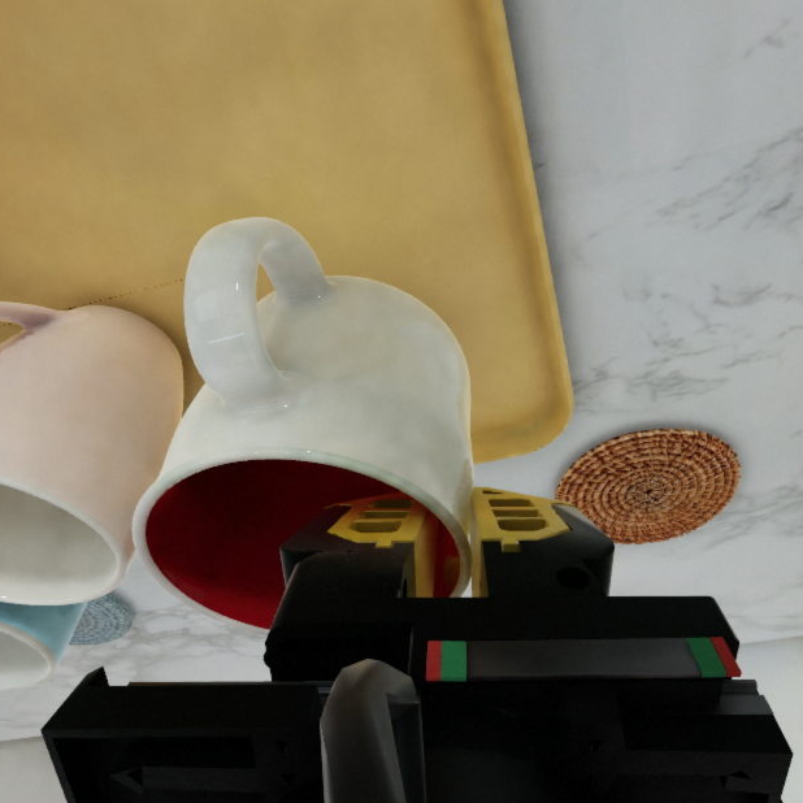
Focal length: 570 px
Along the approach direction, how far must the gripper still advance to reach the brown woven round coaster at pixel (691, 468)?

5.4 in

how far sideways is the brown woven round coaster at pixel (691, 468) from the tool tip

right: 5.3 in

